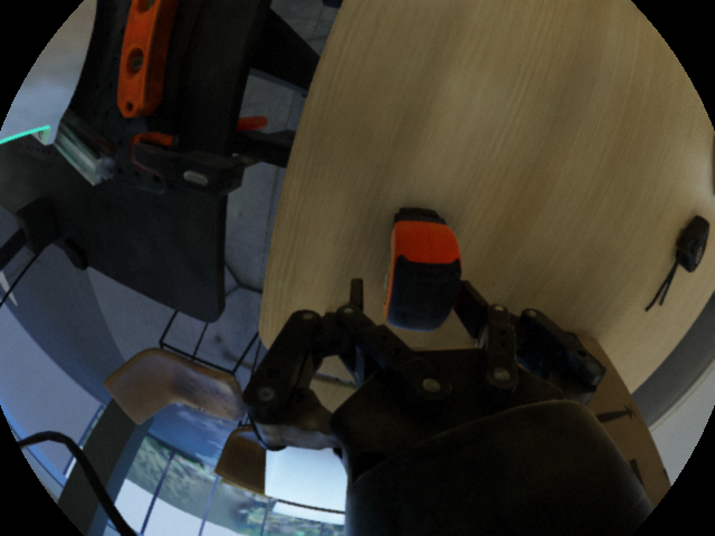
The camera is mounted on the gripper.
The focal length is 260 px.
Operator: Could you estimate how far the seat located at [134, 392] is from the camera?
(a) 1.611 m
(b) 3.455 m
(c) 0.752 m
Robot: (c)
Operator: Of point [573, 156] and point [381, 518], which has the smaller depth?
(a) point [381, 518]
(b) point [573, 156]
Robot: (a)
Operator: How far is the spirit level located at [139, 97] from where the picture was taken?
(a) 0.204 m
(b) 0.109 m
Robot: (b)
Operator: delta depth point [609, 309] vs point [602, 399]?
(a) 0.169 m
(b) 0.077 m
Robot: (b)
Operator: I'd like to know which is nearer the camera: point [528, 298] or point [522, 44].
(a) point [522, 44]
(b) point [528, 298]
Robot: (a)
